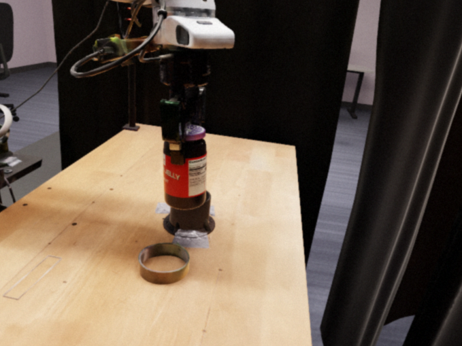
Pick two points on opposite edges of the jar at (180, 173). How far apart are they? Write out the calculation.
Actual size ≈ 7.1 cm
Edges: (163, 173), (206, 173)
Apparent size = 206 - 163 = 43 px
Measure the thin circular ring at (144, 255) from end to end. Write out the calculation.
Actual size ≈ 8.0 cm
Edges: (138, 266), (189, 260)
Apparent size = sqrt((189 - 138)^2 + (266 - 260)^2) = 51 px
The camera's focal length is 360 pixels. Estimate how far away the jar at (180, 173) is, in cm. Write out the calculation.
Depth = focal length * actual size / apparent size = 360 * 7.1 / 43 = 59.4 cm
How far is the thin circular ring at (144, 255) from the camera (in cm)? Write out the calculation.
Depth = focal length * actual size / apparent size = 360 * 8.0 / 51 = 56.5 cm
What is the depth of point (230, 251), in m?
0.677
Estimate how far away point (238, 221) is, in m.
0.777
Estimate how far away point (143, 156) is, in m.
1.043
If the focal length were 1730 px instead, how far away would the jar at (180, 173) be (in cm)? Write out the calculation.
Depth = focal length * actual size / apparent size = 1730 * 7.1 / 43 = 285.7 cm
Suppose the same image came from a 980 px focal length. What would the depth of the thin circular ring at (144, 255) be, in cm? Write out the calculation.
Depth = focal length * actual size / apparent size = 980 * 8.0 / 51 = 153.7 cm
